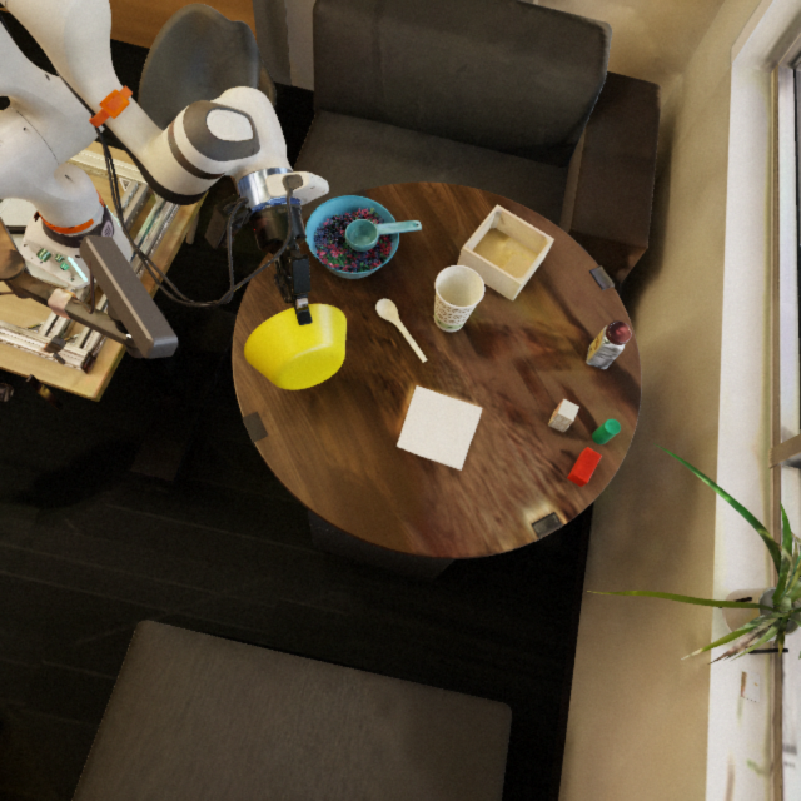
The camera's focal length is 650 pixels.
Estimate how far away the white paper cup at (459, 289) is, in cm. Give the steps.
Real span ≈ 12.3 cm
Opposite edges: (459, 265), (459, 330)
Span in the image = 330 − 265 = 65 px
Depth = focal length × real span ÷ span in the image = 650 × 12.3 ÷ 65 = 123.0 cm
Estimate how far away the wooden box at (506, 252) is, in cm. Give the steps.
Real span ≈ 13.7 cm
Opposite edges: (474, 231), (534, 271)
Span in the image = √((534 − 474)² + (271 − 231)²) = 72 px
Depth = focal length × real span ÷ span in the image = 650 × 13.7 ÷ 72 = 123.7 cm
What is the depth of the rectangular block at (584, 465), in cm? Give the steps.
Real span ≈ 6.4 cm
Opposite edges: (575, 483), (593, 450)
Span in the image = √((593 − 575)² + (483 − 450)²) = 38 px
Depth = focal length × real span ÷ span in the image = 650 × 6.4 ÷ 38 = 109.5 cm
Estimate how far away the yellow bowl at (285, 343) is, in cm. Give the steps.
Real span ≈ 15.6 cm
Opposite edges: (244, 347), (345, 347)
Span in the image = 345 − 244 = 101 px
Depth = focal length × real span ÷ span in the image = 650 × 15.6 ÷ 101 = 100.4 cm
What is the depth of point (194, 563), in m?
2.007
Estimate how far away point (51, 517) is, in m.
2.020
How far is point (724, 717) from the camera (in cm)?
119.4
